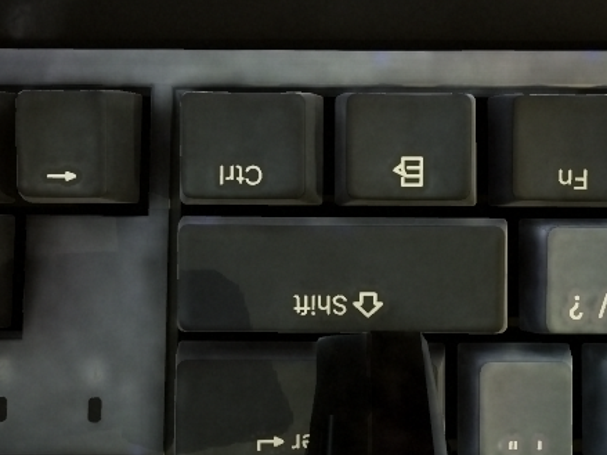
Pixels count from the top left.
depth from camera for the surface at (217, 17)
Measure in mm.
Roughly 149 mm.

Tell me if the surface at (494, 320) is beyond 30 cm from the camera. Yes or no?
no

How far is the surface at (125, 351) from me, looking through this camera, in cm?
Maybe 13.0 cm.

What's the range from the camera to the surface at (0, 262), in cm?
It's 12.9 cm away.

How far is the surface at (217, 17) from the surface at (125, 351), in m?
About 0.061 m, straight-line.

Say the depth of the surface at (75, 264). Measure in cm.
Looks like 13.1 cm.

